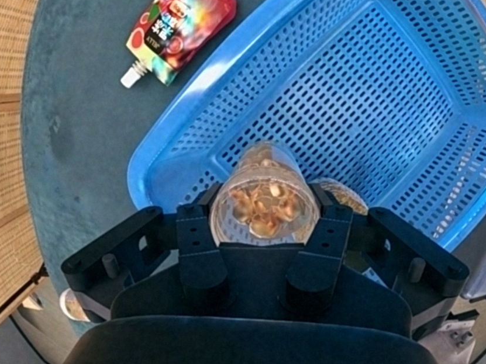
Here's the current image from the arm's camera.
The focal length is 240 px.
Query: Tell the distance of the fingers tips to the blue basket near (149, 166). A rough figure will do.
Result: Something like 9 cm.
